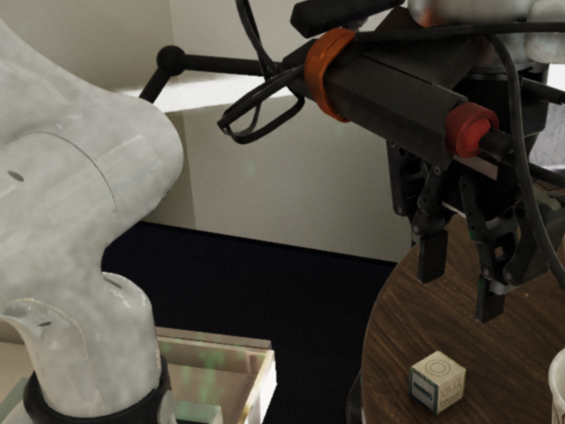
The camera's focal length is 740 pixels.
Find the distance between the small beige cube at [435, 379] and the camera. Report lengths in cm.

54.1 cm

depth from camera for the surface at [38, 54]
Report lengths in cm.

60.4 cm

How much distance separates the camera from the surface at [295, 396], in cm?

205.7 cm

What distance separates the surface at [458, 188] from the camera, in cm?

45.8 cm

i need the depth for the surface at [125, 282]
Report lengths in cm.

67.7 cm

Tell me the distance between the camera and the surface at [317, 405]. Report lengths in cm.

201.8 cm

